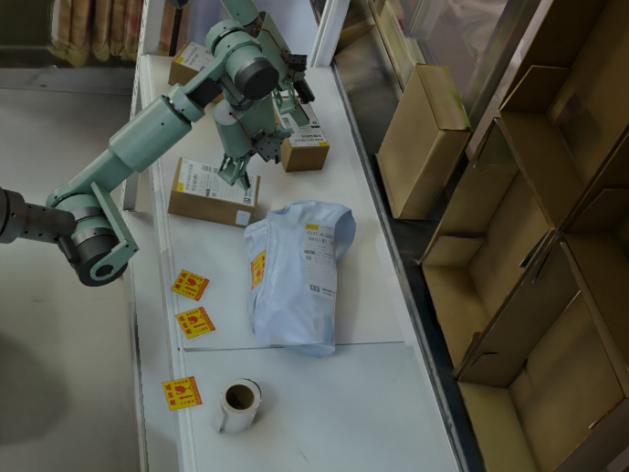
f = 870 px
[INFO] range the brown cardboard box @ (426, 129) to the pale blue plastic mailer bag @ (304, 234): 0.29 meters
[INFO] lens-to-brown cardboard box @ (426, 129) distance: 1.48 meters
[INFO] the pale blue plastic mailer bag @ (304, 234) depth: 1.39 meters
